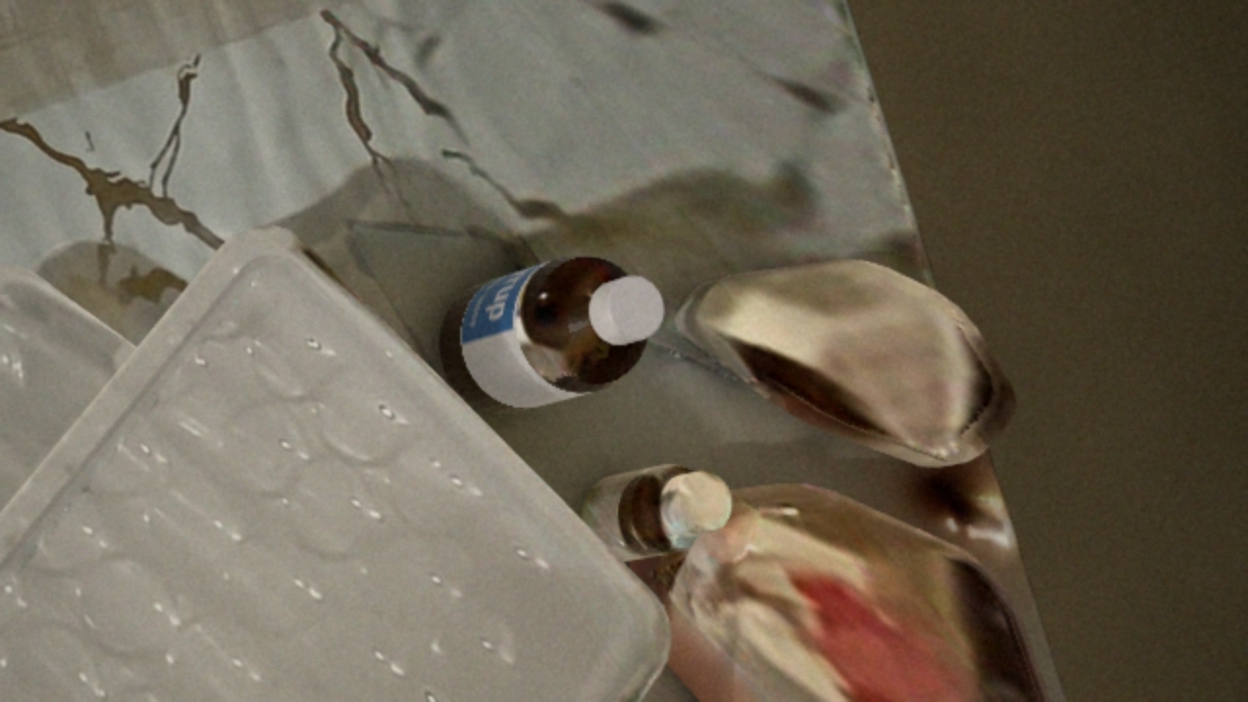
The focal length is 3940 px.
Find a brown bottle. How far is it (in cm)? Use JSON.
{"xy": [494, 351], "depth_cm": 187.4}
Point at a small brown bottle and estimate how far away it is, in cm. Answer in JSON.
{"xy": [623, 513], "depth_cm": 191.1}
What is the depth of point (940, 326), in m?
2.025
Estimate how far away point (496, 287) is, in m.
1.889
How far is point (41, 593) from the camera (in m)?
1.684
